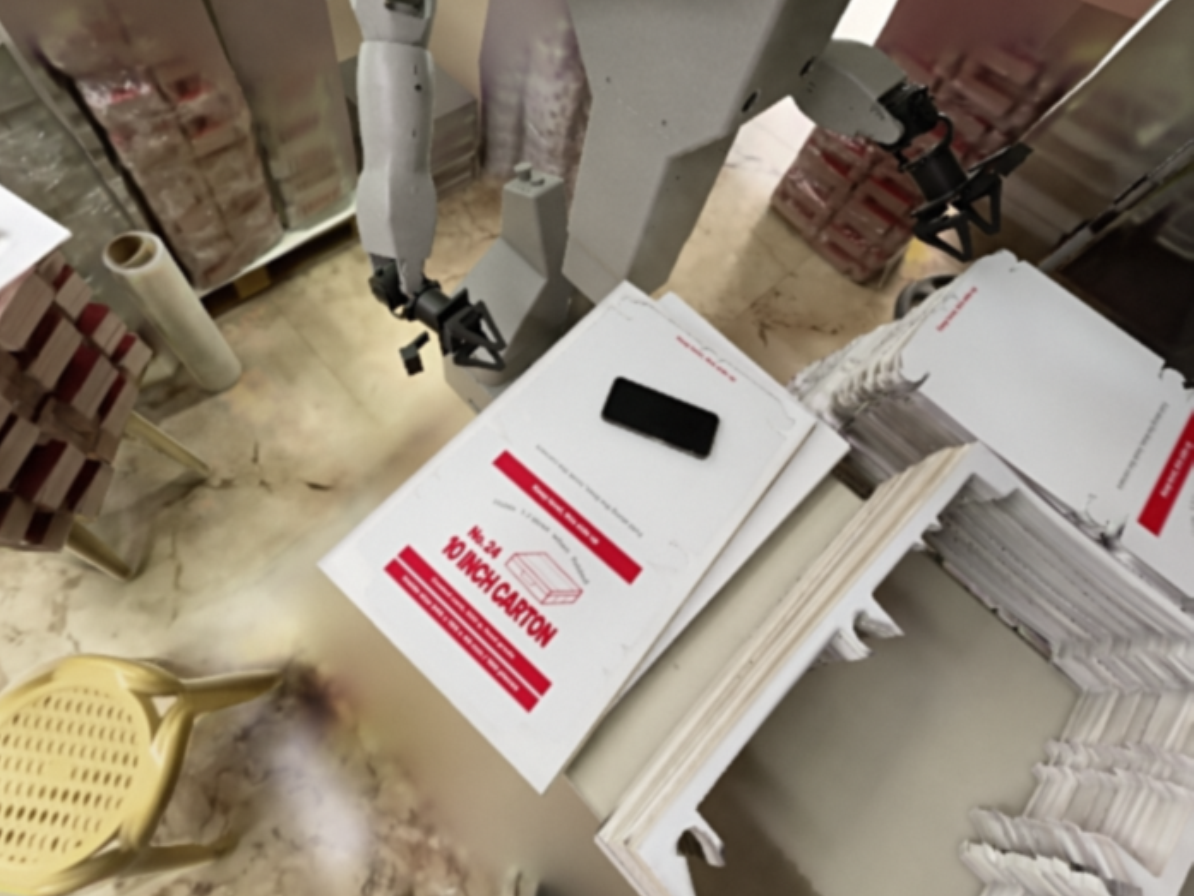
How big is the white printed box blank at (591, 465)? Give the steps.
True size ≈ 61.4 cm
Endpoints: (438, 669), (689, 335)
Apparent size = √((689 − 438)² + (669 − 335)²) = 418 px
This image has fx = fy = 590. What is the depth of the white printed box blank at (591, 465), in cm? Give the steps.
Distance = focal length × true size ÷ apparent size = 590 × 61.4 ÷ 418 = 86.7 cm
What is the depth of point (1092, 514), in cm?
77.0
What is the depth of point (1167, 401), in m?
0.862
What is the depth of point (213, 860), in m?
1.191
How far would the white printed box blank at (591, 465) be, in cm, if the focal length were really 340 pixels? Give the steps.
Distance = focal length × true size ÷ apparent size = 340 × 61.4 ÷ 418 = 49.9 cm
